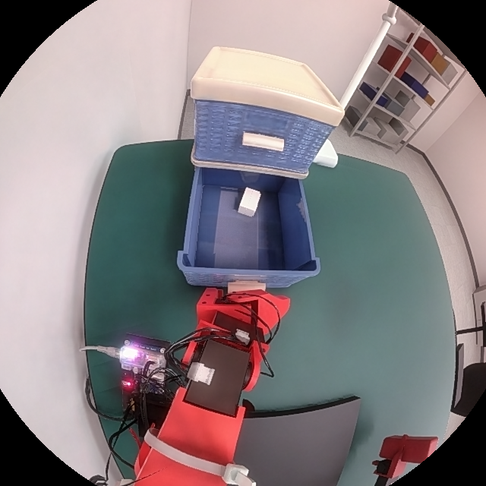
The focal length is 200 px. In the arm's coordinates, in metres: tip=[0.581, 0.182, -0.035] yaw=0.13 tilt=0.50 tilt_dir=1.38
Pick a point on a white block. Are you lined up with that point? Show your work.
White block: at (248, 197)
Going straight down, the gripper lands at: (233, 296)
Gap right in the image ≈ 0.012 m
Gap up in the image ≈ 0.118 m
Image right, in the arm's axes = (cos(yaw), sin(yaw)) = (cos(0.13), sin(0.13)) = (0.992, 0.130)
Image up, in the arm's axes = (-sin(yaw), cos(yaw)) = (-0.130, 0.992)
Move = gap right × image right + gap up × image up = 0.012 × (0.992, 0.130) + 0.118 × (-0.130, 0.992) = (-0.003, 0.119) m
New position = tip + move = (0.581, 0.182) + (-0.003, 0.119) = (0.578, 0.301) m
Length of the move = √((-0.003)² + 0.119²) = 0.119 m
Lined up (within 0.02 m)? 0.119 ≥ 0.02, so no
